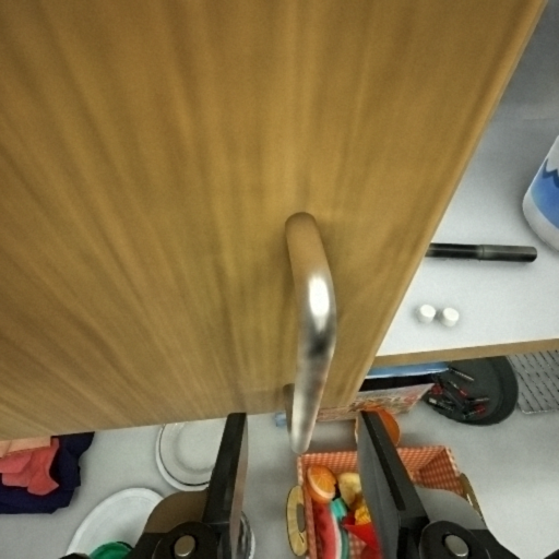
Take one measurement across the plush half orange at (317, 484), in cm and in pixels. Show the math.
Real size ≈ 5.5 cm
Opposite edges: (306, 487), (337, 479)
Size in the image = √((337 - 306)² + (487 - 479)²) = 32 px
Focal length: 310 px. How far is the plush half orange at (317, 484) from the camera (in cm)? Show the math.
Distance from the camera = focal length · real size / size in the image = 310 · 5.5 / 32 = 53.3 cm
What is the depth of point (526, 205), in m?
0.271
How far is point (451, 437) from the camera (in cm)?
62.5
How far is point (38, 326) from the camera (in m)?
0.098
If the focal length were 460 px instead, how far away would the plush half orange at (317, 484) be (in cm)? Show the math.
Distance from the camera = focal length · real size / size in the image = 460 · 5.5 / 32 = 79.1 cm
